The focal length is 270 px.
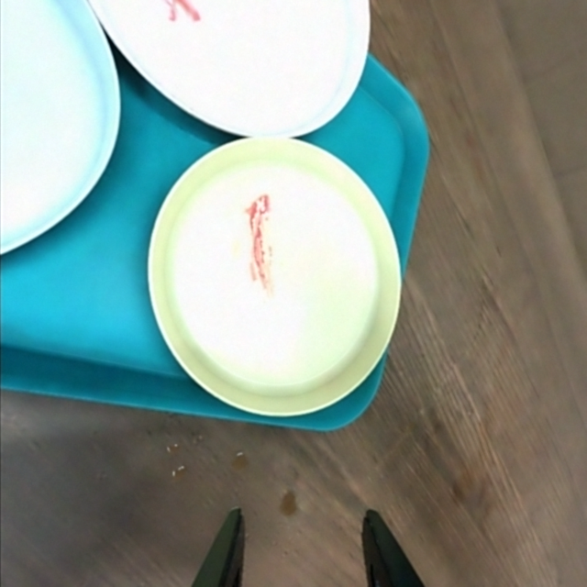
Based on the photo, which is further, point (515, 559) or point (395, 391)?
point (515, 559)

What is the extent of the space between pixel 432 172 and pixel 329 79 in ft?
0.494

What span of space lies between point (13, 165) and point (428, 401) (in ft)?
1.157

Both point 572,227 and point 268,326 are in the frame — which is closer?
point 268,326

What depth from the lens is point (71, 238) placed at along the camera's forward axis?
146 mm

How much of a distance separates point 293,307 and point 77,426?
0.142 metres

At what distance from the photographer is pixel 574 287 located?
0.447 m

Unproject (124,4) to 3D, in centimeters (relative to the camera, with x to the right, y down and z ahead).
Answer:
(-9.7, -16.6, 15.5)

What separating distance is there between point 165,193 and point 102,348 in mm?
98

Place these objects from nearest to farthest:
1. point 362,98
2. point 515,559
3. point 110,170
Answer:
point 110,170
point 362,98
point 515,559

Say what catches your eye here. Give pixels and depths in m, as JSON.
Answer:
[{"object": "pale yellow plate", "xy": [273, 224], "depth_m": 0.194}]

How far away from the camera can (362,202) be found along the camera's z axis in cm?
21.9

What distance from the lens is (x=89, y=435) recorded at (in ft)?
0.488

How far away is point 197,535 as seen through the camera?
171 millimetres

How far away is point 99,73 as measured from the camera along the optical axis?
0.144 metres

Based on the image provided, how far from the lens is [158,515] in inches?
6.38

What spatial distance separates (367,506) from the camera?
0.234 m

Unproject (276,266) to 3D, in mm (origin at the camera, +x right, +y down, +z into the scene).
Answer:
(-12, -19, 193)
